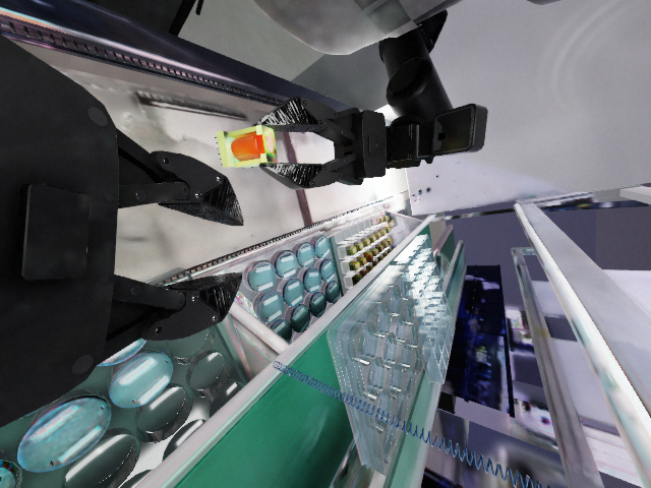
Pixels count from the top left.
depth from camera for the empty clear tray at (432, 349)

53.6 centimetres

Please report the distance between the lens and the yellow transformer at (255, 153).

20.4 centimetres

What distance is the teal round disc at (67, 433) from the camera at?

21.8 centimetres

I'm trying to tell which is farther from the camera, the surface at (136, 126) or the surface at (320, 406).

the surface at (136, 126)

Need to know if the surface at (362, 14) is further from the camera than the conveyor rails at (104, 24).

no

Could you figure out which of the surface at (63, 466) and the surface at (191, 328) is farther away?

the surface at (63, 466)

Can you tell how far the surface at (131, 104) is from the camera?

38.4 centimetres

